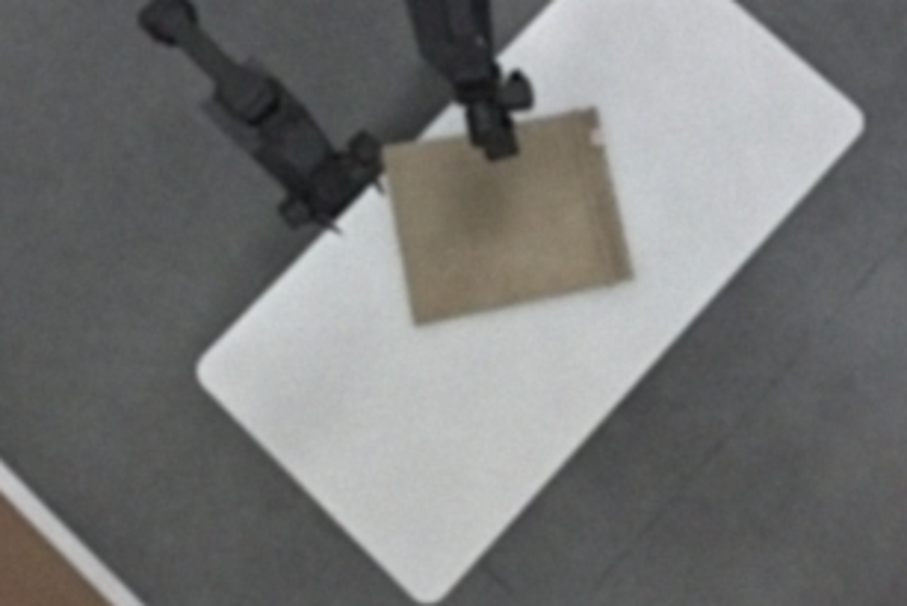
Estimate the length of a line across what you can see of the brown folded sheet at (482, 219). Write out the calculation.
Physical span ≈ 40.2 cm
Edge pixels: (399, 236), (613, 193)
Apparent span = √((613 − 399)² + (236 − 193)²) = 218 px
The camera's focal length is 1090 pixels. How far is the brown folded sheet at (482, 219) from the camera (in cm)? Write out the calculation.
Depth = focal length × physical span ÷ apparent span = 1090 × 40.2 ÷ 218 = 201.0 cm
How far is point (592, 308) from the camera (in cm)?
197.5
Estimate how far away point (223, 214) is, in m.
2.804
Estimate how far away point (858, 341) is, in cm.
277.3
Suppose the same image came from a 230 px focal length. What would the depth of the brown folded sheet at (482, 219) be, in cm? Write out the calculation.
Depth = focal length × physical span ÷ apparent span = 230 × 40.2 ÷ 218 = 42.4 cm
